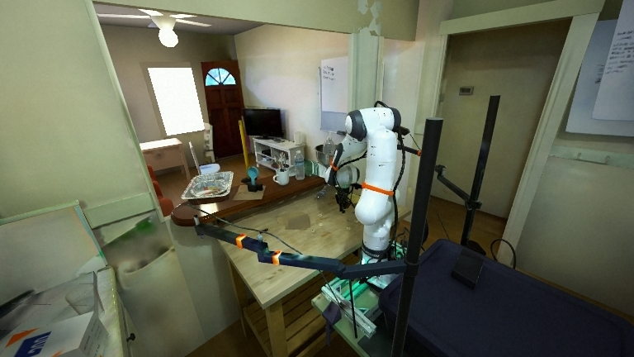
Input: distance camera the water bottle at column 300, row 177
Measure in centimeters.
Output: 161
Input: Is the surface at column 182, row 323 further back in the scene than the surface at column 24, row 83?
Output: yes
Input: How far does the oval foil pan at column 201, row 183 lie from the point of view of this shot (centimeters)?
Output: 150
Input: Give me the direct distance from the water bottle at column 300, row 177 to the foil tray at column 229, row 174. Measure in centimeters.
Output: 47
